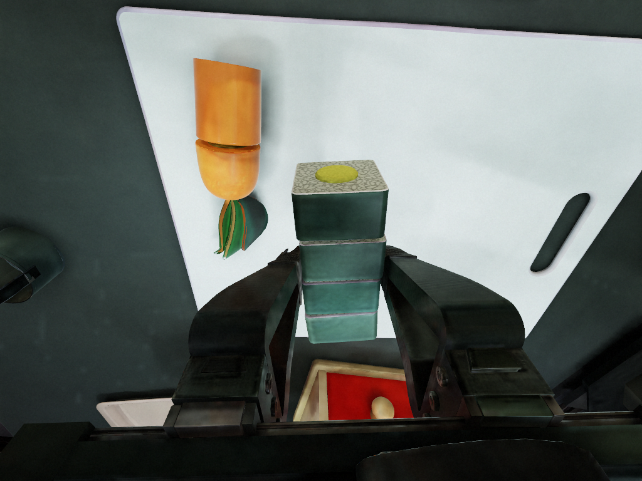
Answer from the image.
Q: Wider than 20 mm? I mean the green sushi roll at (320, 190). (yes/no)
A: yes
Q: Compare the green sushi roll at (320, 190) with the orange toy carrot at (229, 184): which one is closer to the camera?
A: Closer: the green sushi roll
